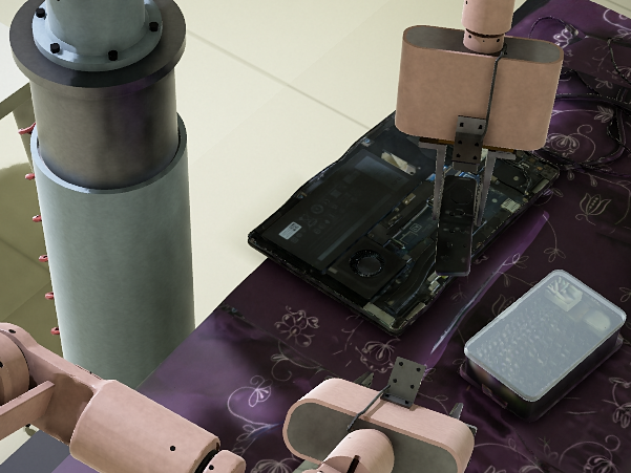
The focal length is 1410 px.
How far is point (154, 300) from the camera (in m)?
1.702
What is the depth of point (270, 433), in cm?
141.7
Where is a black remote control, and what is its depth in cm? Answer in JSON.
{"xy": [462, 203], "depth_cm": 144.8}
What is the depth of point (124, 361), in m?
1.768
